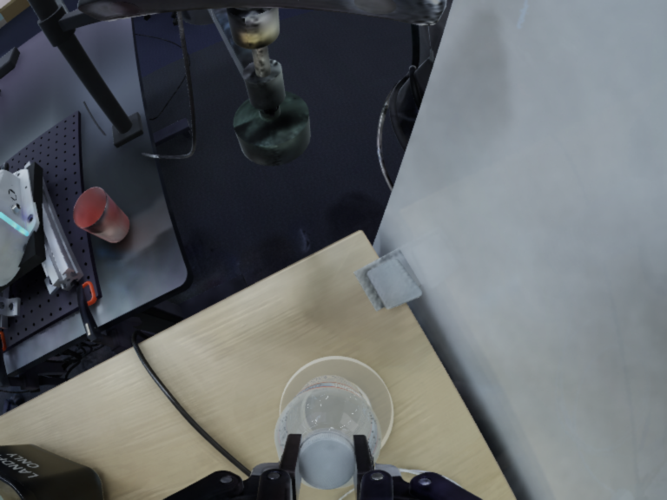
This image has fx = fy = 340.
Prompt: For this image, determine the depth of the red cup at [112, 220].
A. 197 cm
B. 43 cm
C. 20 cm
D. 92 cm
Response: B.

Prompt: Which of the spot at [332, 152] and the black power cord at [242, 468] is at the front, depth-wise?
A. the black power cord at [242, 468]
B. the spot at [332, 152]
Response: A.

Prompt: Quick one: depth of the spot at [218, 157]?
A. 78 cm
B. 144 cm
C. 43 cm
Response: B.

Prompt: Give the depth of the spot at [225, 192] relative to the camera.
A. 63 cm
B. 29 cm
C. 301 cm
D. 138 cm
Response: D.

